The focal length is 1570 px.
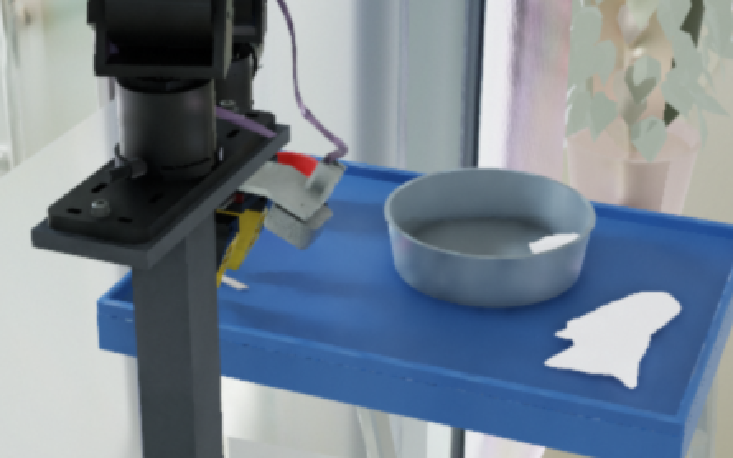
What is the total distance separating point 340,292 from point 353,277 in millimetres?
29

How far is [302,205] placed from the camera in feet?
4.088

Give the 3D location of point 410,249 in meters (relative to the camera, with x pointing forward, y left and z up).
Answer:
(1.304, -0.037, -0.017)

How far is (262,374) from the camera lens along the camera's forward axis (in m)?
1.248

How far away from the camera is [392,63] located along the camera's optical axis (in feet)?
8.407

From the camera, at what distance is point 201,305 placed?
1059 mm

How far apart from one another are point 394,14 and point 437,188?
1149mm

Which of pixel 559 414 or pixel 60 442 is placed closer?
pixel 559 414

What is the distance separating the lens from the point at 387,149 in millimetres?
2632

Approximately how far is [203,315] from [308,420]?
6.172ft

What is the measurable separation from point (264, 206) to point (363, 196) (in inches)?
7.84

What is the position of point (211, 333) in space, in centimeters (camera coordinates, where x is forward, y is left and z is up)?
(108.3, 10.7, -7.2)

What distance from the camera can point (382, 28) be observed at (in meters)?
2.542

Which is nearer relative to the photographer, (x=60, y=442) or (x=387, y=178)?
(x=387, y=178)

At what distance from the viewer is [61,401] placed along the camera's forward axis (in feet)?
5.844

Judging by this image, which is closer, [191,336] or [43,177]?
[191,336]

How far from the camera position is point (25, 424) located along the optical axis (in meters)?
1.714
